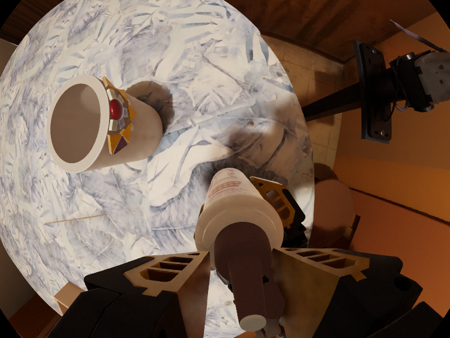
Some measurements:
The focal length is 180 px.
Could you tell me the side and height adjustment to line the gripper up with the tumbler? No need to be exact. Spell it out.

left eleven centimetres, then up seven centimetres

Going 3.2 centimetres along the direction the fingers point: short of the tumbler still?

yes

